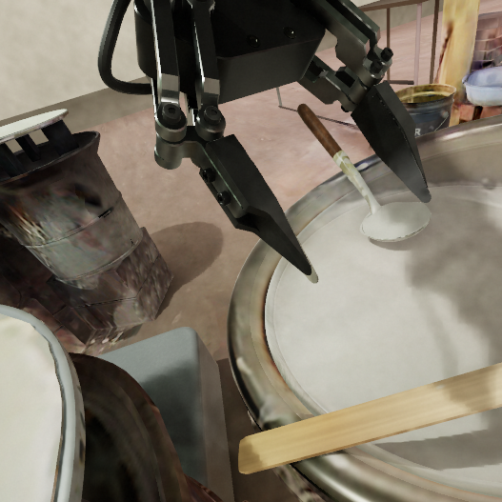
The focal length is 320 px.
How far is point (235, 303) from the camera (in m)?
0.38
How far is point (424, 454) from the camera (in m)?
0.25
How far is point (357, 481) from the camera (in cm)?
19.4
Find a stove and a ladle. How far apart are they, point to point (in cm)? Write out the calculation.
Stove: pixel (28, 185), depth ≈ 94.0 cm
Ladle: pixel (405, 216), depth ≈ 46.0 cm
Difference across the image ≈ 96.4 cm
Depth difference = 94.0 - 46.0 = 48.0 cm
Straight-line distance = √(difference across the image² + depth difference²) = √(96.4² + 48.0²) = 107.7 cm
